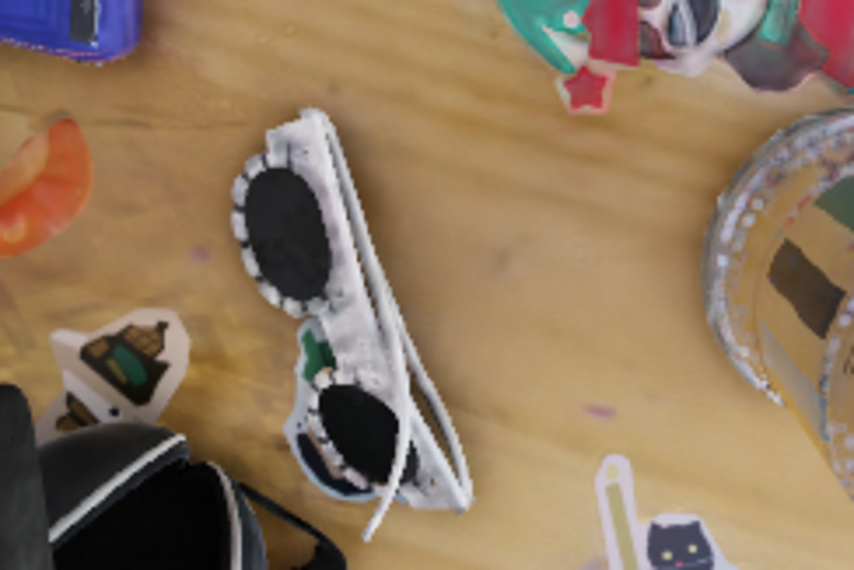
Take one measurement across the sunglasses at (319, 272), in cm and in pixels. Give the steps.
True span ≈ 11.3 cm
Opposite edges: (266, 138), (413, 506)
Span in pixels = √((413 − 266)² + (506 − 138)²) = 396 px
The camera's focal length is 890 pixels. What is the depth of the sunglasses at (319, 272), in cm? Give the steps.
Distance = focal length × true span / span in pixels = 890 × 11.3 / 396 = 25.4 cm
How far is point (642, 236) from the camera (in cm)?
25.4
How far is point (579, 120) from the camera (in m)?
0.25
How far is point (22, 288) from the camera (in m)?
0.27
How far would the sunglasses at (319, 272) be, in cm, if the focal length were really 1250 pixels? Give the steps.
Distance = focal length × true span / span in pixels = 1250 × 11.3 / 396 = 35.7 cm
